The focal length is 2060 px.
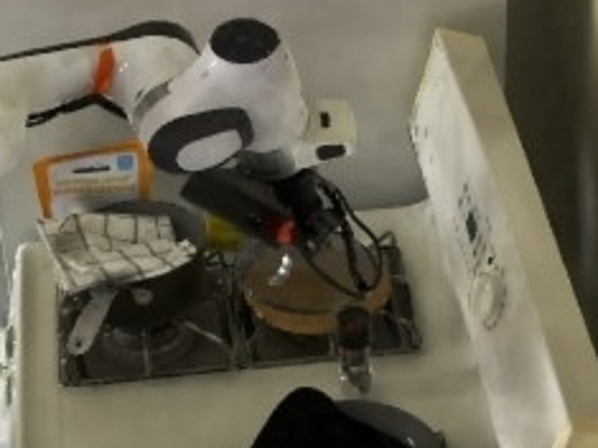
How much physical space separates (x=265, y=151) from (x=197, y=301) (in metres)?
0.402

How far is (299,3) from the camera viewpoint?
8.421 ft

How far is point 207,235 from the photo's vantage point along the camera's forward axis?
263.2cm

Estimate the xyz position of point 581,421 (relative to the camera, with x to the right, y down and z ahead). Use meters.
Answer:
(0.270, 0.188, 1.972)

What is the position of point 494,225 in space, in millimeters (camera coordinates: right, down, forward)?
(215, 1, 2267)

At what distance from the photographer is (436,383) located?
2.447 m

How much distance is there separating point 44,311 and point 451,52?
602mm

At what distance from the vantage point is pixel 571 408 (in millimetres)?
1984

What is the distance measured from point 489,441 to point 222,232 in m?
0.484

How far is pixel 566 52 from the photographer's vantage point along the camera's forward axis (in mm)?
2822

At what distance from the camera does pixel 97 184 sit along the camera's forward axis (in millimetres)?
2566

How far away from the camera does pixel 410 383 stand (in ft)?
8.036

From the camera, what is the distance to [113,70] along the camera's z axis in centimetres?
215.2

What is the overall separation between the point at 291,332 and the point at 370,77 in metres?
0.345
